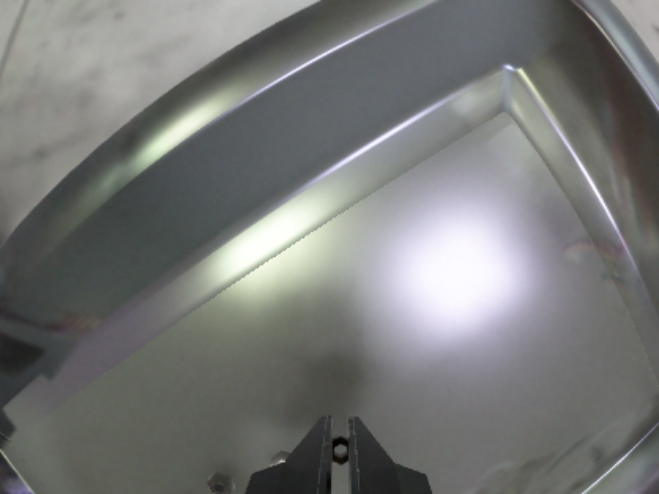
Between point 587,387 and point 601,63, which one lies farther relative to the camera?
point 587,387

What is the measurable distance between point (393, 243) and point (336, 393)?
0.145 ft

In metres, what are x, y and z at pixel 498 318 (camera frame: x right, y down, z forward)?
(0.047, 0.020, 0.096)

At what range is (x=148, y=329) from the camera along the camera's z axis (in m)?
0.101

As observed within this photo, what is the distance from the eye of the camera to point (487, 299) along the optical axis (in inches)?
3.79

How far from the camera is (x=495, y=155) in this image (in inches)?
3.71

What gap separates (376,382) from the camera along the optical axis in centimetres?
9.9

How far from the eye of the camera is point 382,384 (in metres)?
0.099

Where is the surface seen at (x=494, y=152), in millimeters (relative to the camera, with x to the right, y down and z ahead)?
(45, -26, 94)

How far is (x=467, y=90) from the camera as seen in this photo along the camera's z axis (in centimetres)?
9.4

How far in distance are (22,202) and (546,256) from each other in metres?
0.173

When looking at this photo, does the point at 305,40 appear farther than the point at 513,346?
No

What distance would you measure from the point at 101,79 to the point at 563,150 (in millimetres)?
146

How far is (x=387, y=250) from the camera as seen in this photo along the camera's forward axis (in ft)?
0.318

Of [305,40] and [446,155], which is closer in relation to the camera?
[305,40]

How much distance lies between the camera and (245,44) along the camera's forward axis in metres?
0.073

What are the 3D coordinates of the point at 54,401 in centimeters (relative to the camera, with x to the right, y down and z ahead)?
(-10.2, 5.6, 10.5)

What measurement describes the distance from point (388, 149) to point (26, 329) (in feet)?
0.391

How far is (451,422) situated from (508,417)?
0.061 feet

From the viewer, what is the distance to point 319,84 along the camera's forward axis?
7.8cm

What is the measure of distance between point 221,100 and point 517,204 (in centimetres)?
8.0
